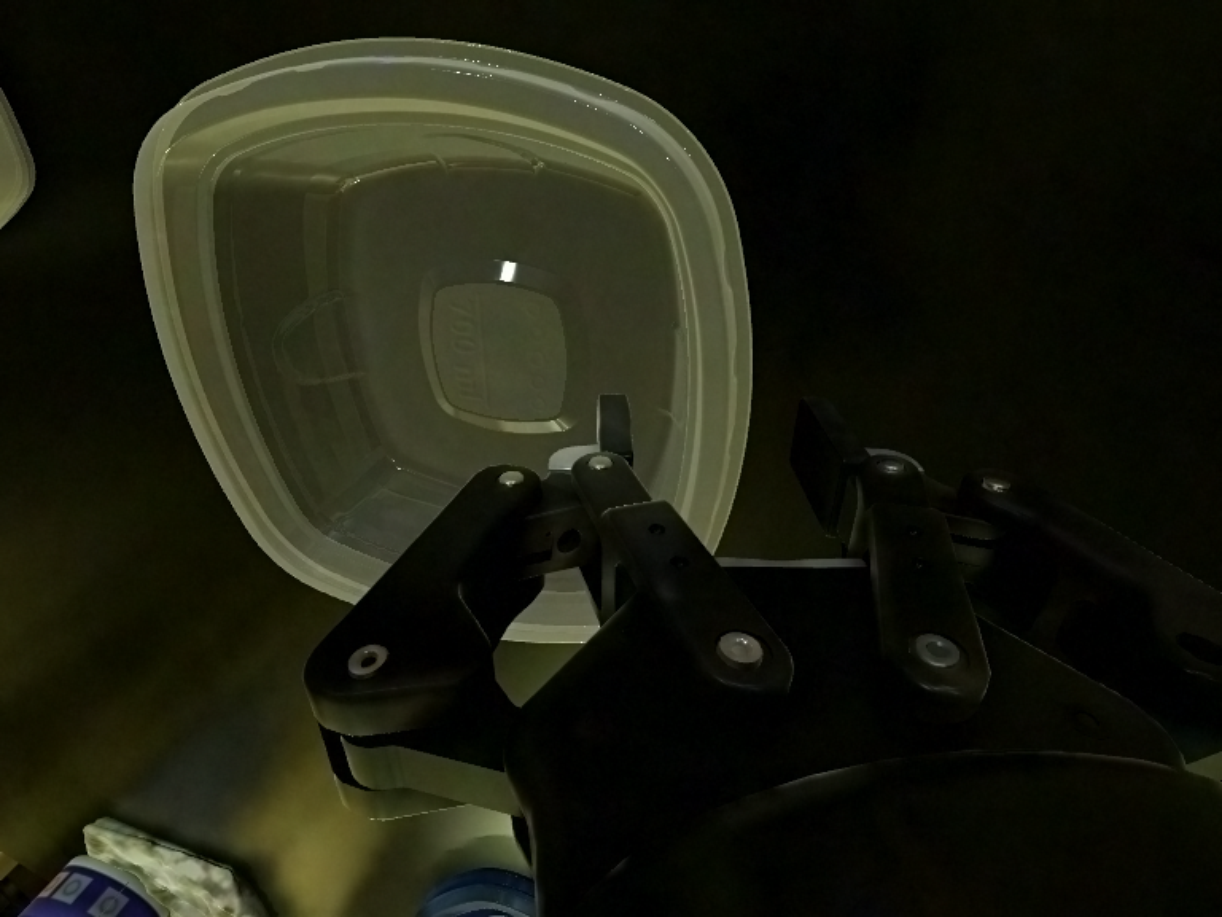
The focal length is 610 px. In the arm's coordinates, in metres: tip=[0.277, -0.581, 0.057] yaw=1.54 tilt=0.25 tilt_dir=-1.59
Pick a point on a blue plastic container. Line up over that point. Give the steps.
Blue plastic container: pixel (505, 882)
Going straight down, the gripper lands at: (717, 375)
Gap right in the image ≈ -0.101 m
Gap up in the image ≈ -0.358 m
Image right, in the arm's axes = (cos(yaw), sin(yaw)) = (cos(1.54), sin(1.54)) = (0.031, 1.000)
Image up, in the arm's axes = (-sin(yaw), cos(yaw)) = (-1.000, 0.031)
Move = gap right * image right + gap up * image up = -0.101 * (0.031, 1.000) + (-0.358) * (-1.000, 0.031) = (0.355, -0.112) m
Target = tip + move = (0.277, -0.581) + (0.355, -0.112) = (0.632, -0.693) m
Distance to move = sqrt(0.355^2 + (-0.112)^2) = 0.372 m
Already lined up (within 0.02 m)? 0.372 >= 0.02, so no
